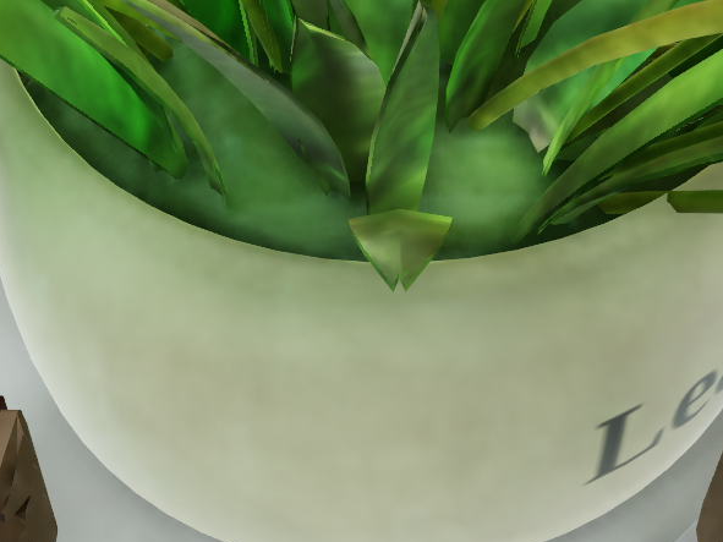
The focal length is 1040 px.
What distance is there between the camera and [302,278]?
0.096 metres

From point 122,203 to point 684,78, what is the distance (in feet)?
0.171

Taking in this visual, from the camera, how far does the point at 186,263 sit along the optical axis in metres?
0.098

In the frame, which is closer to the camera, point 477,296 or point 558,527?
point 477,296

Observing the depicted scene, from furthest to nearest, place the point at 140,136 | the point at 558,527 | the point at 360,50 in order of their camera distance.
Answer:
the point at 558,527 → the point at 140,136 → the point at 360,50

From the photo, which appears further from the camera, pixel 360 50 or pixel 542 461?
pixel 542 461

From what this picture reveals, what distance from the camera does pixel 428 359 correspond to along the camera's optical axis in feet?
0.339

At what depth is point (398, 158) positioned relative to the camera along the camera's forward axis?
83 millimetres

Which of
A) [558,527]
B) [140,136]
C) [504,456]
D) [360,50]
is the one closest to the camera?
[360,50]

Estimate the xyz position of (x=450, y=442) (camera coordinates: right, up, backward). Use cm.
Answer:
(1.0, -1.9, -11.6)

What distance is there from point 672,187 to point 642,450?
41 millimetres

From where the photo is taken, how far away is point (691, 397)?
0.132 meters

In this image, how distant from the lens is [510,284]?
9.7 centimetres

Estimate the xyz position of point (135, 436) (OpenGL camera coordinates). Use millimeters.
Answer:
(-29, -21, -131)

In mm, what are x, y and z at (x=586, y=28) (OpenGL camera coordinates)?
(19, 21, -89)

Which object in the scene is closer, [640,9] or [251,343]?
[640,9]

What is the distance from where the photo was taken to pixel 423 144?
8.3cm

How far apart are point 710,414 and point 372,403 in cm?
6.1

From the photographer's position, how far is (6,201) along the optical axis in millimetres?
114

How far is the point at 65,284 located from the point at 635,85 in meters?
0.063

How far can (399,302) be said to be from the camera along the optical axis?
97 mm
